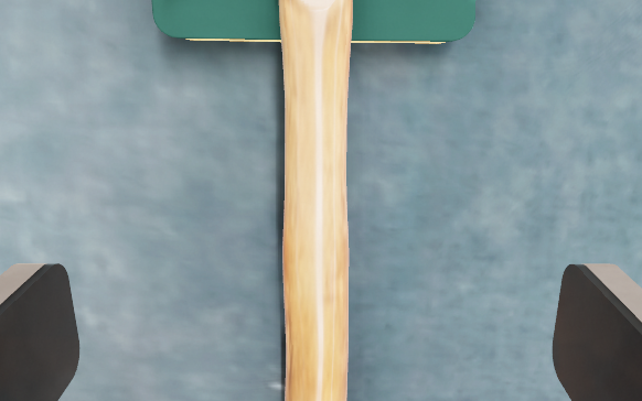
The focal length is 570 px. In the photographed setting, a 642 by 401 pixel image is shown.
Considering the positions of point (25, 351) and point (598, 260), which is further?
point (598, 260)

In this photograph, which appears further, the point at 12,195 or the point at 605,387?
the point at 12,195

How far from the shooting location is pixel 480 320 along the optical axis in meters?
0.254

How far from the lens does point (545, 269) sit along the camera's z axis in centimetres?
24.9

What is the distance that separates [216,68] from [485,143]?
114mm

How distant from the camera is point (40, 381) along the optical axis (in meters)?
0.090

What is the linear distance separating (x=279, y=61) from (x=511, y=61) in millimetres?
93

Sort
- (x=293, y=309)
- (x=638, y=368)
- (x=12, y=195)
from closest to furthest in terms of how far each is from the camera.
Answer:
1. (x=638, y=368)
2. (x=293, y=309)
3. (x=12, y=195)

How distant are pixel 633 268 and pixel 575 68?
9.1 cm

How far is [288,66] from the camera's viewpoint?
0.645 feet

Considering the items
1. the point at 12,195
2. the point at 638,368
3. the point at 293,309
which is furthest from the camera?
the point at 12,195

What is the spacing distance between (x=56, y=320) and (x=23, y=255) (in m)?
0.177

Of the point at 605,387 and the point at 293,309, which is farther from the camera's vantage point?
the point at 293,309

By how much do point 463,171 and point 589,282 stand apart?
0.154 meters

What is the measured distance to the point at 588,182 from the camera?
240mm

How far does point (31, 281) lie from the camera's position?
8.9cm

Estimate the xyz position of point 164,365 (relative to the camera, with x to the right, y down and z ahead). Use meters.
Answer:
(-0.071, 0.075, 0.261)

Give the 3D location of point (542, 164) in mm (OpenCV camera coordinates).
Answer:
(92, -15, 238)

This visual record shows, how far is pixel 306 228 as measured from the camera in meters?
0.211

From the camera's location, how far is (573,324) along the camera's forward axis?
9.4 centimetres

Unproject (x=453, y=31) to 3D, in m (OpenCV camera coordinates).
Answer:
(0.047, -0.060, 0.202)

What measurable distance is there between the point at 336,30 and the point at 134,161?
10.5 centimetres

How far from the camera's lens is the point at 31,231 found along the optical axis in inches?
9.76
